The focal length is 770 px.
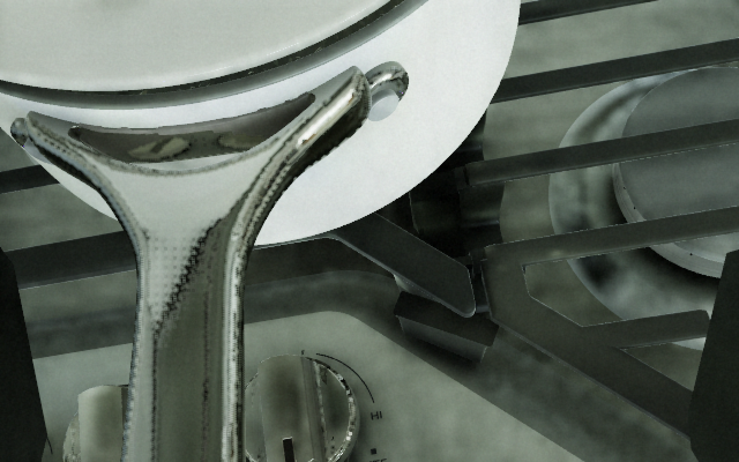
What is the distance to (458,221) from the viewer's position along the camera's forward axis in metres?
0.30

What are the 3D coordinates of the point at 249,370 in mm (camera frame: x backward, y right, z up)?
(-298, -46, -54)

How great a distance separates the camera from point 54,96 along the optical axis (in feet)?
0.60

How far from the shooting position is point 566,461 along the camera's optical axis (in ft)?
0.90

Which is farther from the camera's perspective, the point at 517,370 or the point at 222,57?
the point at 517,370

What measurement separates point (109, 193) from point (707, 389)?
146 millimetres

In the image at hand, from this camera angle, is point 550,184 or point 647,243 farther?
point 550,184

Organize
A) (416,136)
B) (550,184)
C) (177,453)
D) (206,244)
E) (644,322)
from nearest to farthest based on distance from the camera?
(177,453) < (206,244) < (416,136) < (644,322) < (550,184)

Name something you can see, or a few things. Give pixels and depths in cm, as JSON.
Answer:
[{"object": "stove grate", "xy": [601, 363], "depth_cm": 25.4}, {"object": "white saucepan", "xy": [226, 201], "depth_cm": 17.4}]

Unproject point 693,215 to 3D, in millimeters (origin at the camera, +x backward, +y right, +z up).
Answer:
(-272, 114, 5)

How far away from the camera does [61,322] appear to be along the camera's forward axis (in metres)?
0.35

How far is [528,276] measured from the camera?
1.106 feet

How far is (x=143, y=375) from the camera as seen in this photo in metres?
0.15

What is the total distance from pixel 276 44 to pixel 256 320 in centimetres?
15.1

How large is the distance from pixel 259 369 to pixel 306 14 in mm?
127

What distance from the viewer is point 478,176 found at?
0.943ft

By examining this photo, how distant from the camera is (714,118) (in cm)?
31.5

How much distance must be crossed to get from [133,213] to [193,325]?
1.31 inches
